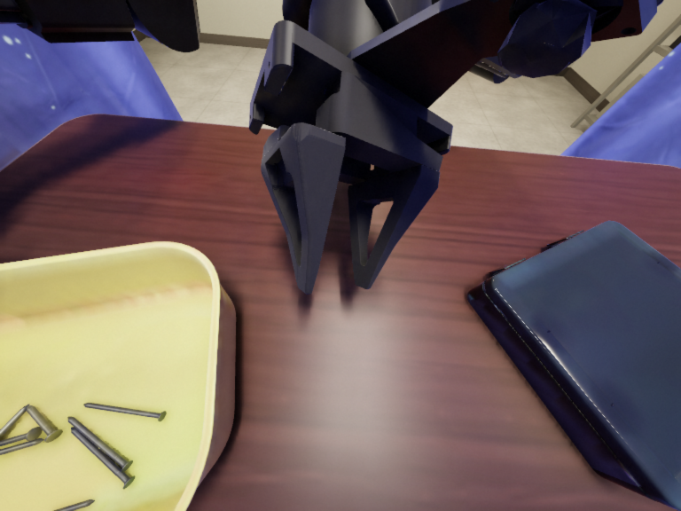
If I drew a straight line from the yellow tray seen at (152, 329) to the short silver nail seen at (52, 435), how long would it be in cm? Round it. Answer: 8
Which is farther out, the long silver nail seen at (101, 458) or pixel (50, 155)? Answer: pixel (50, 155)
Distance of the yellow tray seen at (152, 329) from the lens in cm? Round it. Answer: 18
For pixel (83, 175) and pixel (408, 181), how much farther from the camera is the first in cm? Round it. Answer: 16
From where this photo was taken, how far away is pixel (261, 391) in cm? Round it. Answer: 16
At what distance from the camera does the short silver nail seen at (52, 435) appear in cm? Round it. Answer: 14
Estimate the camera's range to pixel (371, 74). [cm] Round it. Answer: 8
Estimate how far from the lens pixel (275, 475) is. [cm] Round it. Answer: 14
